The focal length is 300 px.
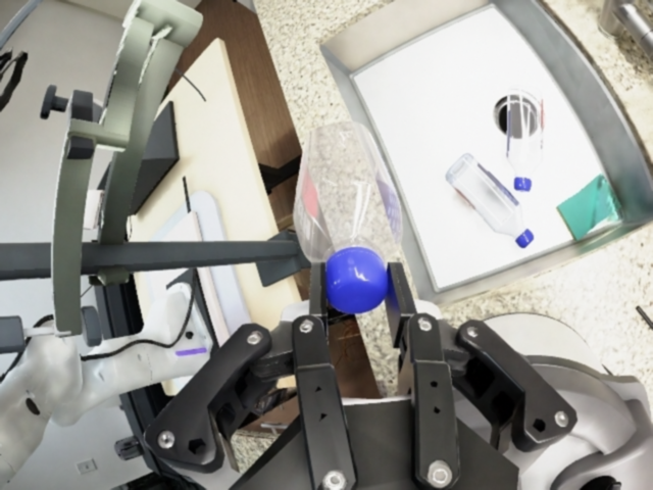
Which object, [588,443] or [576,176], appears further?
[576,176]

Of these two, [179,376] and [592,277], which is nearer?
[592,277]

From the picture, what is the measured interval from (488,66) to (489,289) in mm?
430

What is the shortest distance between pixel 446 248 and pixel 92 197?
0.535m

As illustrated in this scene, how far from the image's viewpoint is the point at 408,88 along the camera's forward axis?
1.787ft

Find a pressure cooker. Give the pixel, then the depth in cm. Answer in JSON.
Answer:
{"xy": [518, 331], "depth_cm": 23.0}

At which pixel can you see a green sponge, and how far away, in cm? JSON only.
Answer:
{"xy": [599, 197], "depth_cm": 34.5}

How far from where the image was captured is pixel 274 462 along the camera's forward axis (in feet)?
0.211

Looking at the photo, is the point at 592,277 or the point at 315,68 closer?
the point at 592,277

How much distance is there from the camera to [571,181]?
1.271ft

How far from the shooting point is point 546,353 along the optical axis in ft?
0.561

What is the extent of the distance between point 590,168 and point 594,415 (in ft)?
1.501

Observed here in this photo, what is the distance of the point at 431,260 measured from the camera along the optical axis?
528 millimetres

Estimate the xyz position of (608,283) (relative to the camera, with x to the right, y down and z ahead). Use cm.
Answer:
(35.0, 4.7, 25.3)

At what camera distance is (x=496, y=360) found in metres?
0.087

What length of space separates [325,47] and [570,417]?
0.639 metres

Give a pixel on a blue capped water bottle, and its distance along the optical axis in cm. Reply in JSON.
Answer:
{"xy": [522, 120], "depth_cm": 37.9}

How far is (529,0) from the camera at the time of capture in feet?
0.958

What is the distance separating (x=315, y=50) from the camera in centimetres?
48.3

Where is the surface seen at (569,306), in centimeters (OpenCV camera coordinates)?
(30.4, 7.7, 28.2)
